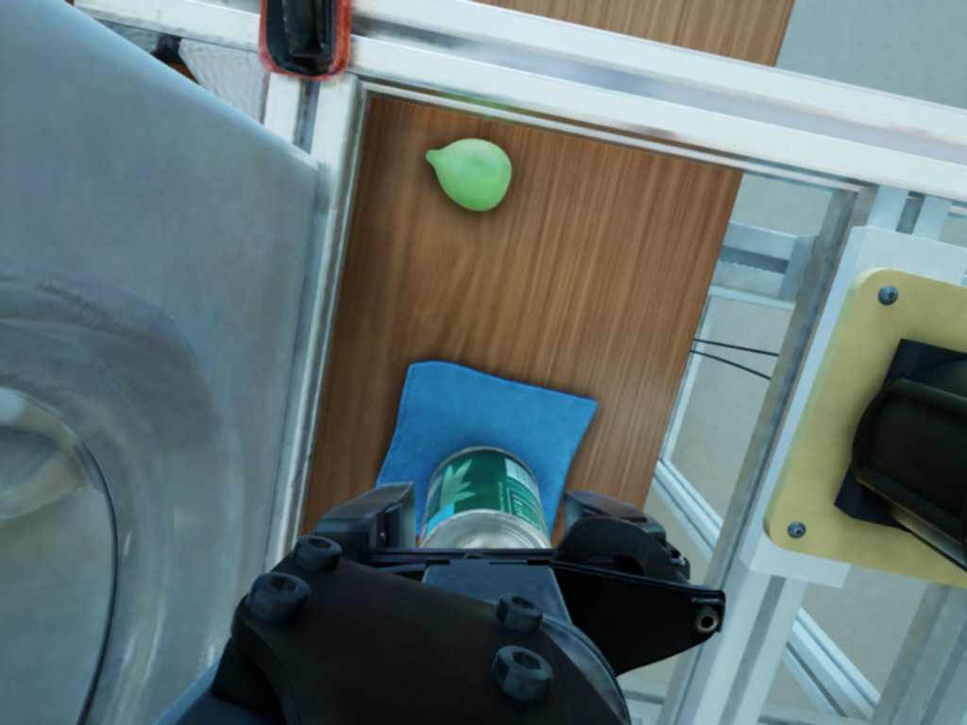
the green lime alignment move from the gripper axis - left 0.5 centimeters, up 14.6 centimeters
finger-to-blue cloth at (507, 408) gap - 13.2 centimeters
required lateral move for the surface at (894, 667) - right
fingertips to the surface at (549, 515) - 15.2 centimeters
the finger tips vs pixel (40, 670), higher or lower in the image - higher
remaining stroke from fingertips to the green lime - 7.7 centimeters
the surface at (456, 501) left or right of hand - left
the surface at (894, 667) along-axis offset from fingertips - 24.0 centimeters
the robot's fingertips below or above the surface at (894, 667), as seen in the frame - above
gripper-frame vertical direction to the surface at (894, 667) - down
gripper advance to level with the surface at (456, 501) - 7.2 centimeters
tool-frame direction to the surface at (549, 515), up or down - down
